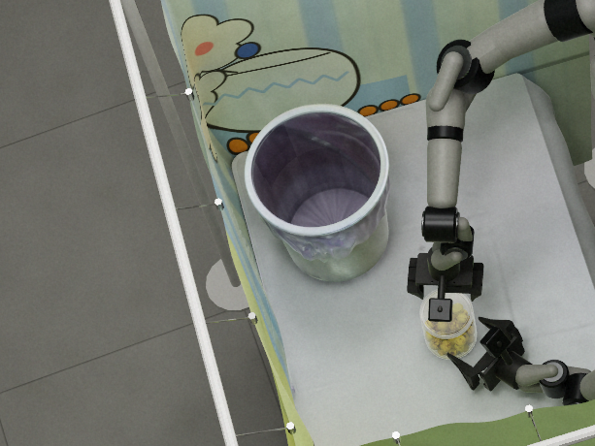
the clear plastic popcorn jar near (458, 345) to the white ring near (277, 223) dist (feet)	1.4
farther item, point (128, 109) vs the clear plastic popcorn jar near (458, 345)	point (128, 109)
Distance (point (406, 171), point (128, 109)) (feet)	3.9
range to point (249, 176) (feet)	14.5
